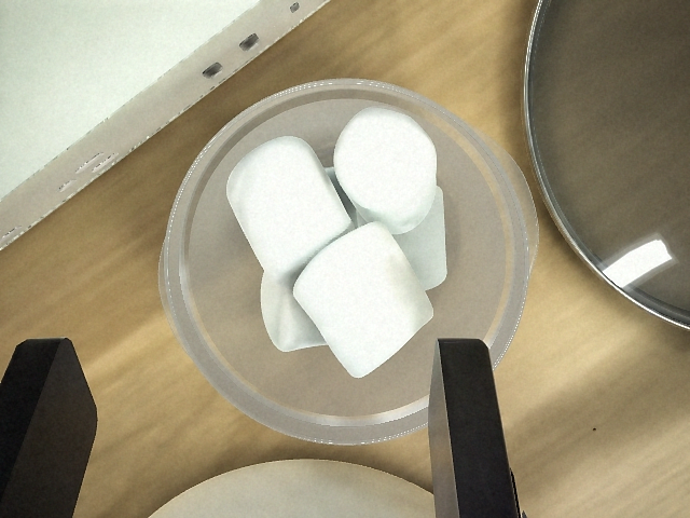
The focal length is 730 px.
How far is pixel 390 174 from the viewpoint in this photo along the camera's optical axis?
0.188 m

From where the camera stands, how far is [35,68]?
0.188 meters

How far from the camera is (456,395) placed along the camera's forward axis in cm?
9.4

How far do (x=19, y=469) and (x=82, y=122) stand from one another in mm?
122

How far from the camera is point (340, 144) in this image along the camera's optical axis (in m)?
0.195

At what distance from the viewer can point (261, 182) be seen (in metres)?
0.188

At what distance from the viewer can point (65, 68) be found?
188 millimetres

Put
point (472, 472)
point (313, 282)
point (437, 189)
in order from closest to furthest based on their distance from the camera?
point (472, 472)
point (313, 282)
point (437, 189)

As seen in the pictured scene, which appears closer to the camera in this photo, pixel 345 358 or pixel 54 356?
pixel 54 356

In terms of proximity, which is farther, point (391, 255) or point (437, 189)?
point (437, 189)

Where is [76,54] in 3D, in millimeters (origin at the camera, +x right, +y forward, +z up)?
(-69, 188, 53)

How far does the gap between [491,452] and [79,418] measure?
0.061m

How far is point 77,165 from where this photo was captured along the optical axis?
214 millimetres

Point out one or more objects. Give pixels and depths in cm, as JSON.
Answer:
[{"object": "marshmallow", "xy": [378, 314], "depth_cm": 18.2}]

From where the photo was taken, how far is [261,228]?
188 mm

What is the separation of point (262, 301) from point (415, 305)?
0.202ft

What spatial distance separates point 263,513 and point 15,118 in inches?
5.00

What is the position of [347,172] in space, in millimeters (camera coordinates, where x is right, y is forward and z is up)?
(1, 192, 23)
